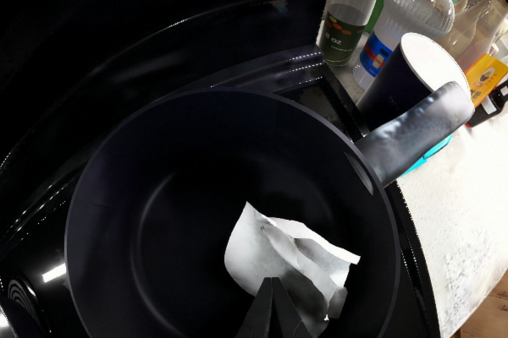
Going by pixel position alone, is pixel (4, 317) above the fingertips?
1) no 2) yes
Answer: 1
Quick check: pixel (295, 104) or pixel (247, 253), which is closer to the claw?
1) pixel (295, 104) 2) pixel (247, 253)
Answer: 2
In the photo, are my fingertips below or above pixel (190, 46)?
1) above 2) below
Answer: 2
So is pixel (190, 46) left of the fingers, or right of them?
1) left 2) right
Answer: 1
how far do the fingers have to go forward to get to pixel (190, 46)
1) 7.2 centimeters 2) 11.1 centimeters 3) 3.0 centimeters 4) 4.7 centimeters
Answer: 2
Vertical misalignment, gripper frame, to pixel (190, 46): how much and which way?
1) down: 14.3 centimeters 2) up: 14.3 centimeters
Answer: 2
